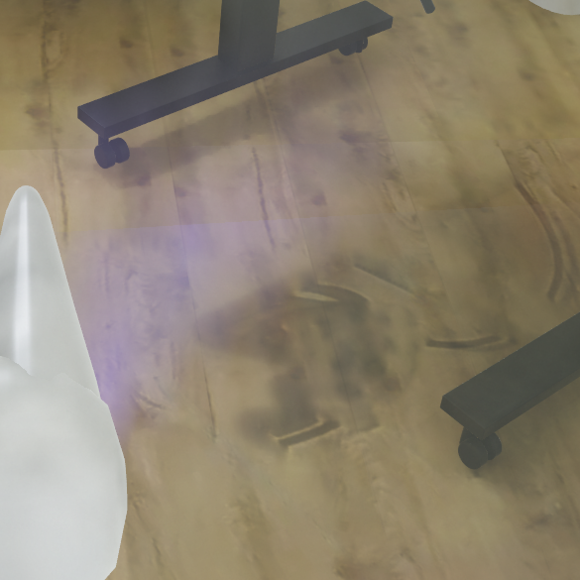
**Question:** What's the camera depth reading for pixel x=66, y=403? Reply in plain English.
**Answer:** Roughly 23.7 centimetres from the viewpoint.

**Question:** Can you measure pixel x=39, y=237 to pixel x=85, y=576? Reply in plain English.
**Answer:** Roughly 8.1 centimetres.

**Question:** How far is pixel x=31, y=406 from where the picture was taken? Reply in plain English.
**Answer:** The depth is 23.3 centimetres.

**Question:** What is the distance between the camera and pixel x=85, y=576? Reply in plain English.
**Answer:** Maybe 23.6 centimetres.

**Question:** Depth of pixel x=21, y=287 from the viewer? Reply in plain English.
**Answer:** 26.6 centimetres from the camera.

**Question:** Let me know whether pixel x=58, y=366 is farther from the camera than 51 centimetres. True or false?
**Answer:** false

